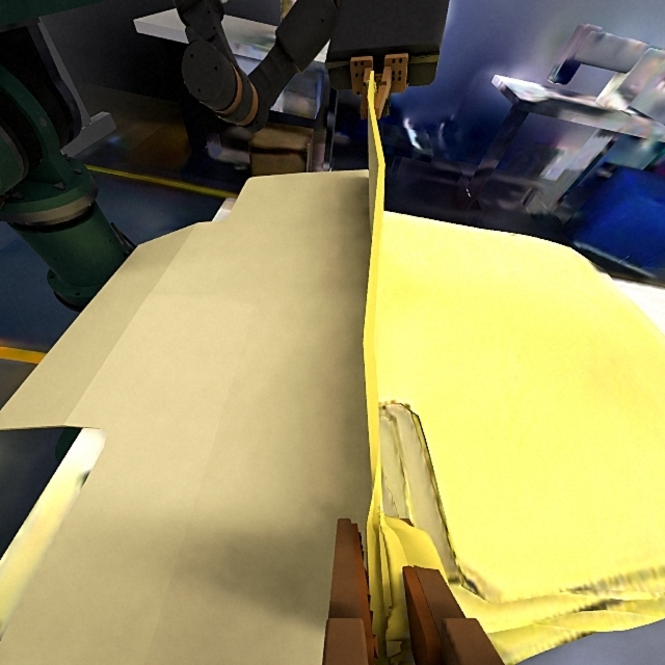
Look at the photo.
<question>Looking at this photo, is the yellow fabric at <579, 619> or the surface at <418, 70> farther from where the picture was taken?</question>
<answer>the surface at <418, 70></answer>
<question>From where this photo was taken, how far away is the surface at <551, 564>? (in cm) A rough figure will do.</question>
<answer>around 19 centimeters</answer>
<question>Is the surface at <302, 314> nearer than 40 centimeters to the camera or not?</question>
<answer>yes</answer>
<question>Tell me which of the surface at <409, 449> and the surface at <297, 474> is more distant from the lens.</question>
<answer>the surface at <409, 449></answer>
<question>Does the surface at <102, 404> sit beyond the 40 centimeters mark from the camera?</question>
<answer>no</answer>
<question>what depth is the surface at <43, 244> at
(in cm) A rough figure will do.</question>
<answer>around 35 centimeters</answer>
